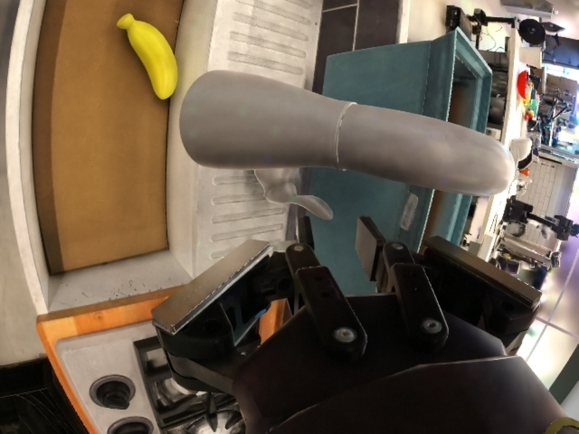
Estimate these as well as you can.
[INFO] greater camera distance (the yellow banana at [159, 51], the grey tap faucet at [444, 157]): The yellow banana.
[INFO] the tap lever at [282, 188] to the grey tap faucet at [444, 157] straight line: 16.5 cm.
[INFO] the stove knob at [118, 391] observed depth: 21.6 cm.
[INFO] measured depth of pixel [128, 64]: 24.5 cm.
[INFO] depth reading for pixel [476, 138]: 6.8 cm.
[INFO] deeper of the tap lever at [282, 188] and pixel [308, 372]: The tap lever at [282, 188].
